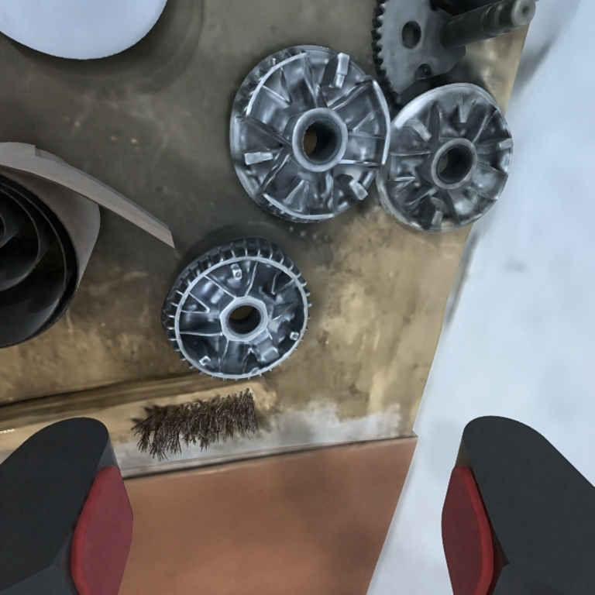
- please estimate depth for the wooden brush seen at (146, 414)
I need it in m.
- 0.289 m
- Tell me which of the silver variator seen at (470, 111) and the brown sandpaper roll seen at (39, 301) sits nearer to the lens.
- The brown sandpaper roll
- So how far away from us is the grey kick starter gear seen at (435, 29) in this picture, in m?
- 0.267 m
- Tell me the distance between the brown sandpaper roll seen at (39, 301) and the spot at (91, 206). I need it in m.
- 0.059 m
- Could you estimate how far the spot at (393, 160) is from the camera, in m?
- 0.289 m
